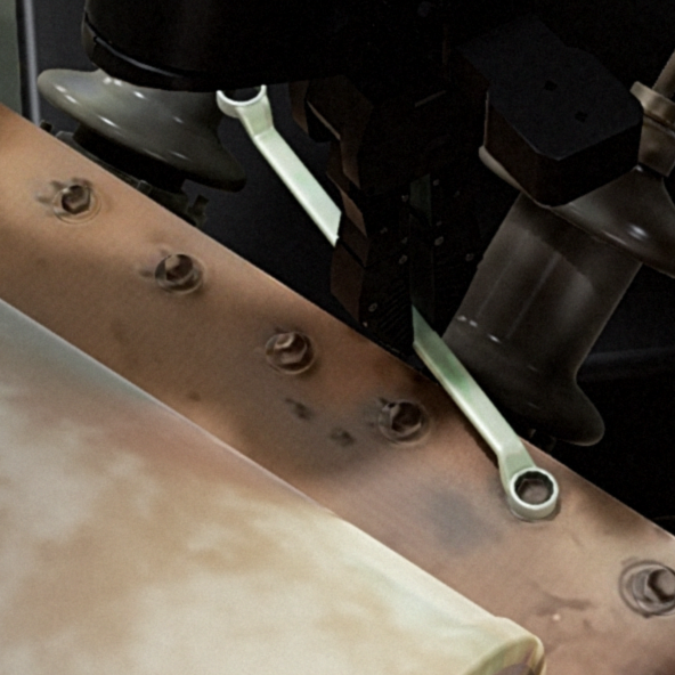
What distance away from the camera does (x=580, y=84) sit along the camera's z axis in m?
0.747

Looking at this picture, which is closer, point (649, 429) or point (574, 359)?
point (574, 359)

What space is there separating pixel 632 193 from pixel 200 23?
32.8 centimetres

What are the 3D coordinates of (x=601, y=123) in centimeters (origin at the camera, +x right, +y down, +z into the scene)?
(9.9, -8.0, 73.4)

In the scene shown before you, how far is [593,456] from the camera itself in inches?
58.66

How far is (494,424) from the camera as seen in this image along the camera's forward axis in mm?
919

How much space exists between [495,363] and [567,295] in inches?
1.97

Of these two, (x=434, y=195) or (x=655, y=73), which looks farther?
(x=655, y=73)

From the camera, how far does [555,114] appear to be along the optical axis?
738mm

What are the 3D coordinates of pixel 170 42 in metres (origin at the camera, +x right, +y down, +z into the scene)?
(-0.061, -0.108, 0.719)

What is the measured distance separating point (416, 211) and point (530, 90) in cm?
17.2

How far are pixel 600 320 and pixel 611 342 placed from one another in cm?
41.1

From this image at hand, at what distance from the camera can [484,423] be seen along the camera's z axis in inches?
36.19

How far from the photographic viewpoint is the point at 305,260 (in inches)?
57.11

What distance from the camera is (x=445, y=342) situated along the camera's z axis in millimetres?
986

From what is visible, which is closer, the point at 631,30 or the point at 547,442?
the point at 547,442

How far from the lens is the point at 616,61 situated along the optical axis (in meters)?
1.571
